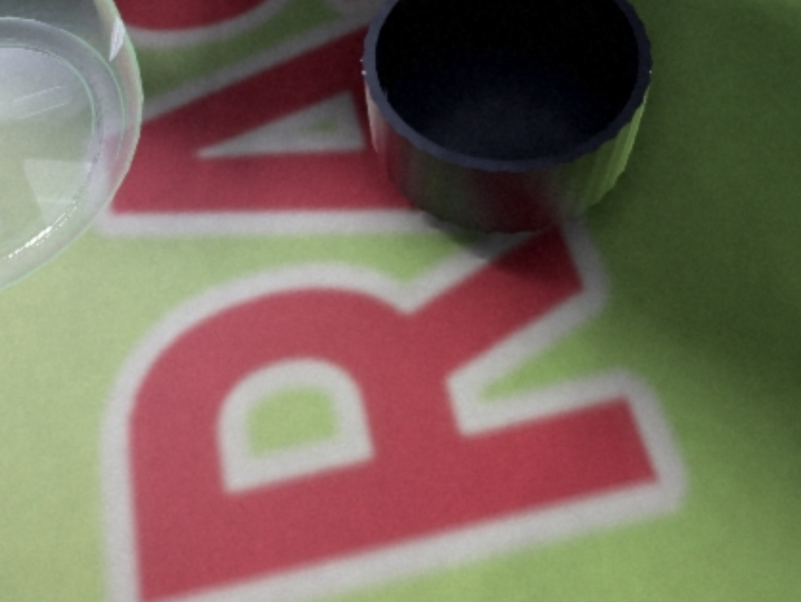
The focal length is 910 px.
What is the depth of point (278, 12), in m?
0.161
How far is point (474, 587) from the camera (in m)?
0.108
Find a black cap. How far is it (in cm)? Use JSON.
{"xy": [562, 64], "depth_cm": 14.7}
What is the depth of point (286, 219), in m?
0.138
